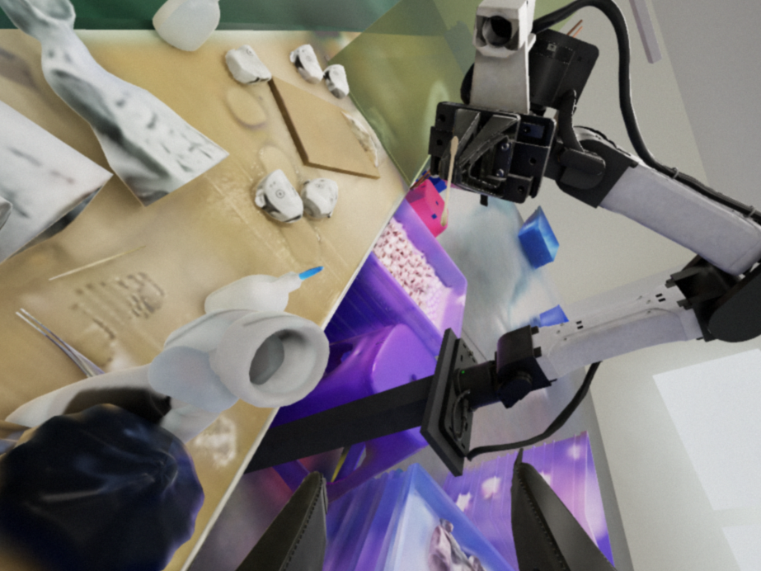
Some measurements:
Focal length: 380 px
the white rounded block at (323, 197) lateral side vs the fingertips: Left.
shift to point the gripper at the point at (597, 172): Right: 167 mm, up: 26 mm.
required lateral move for the point at (321, 214): Left.
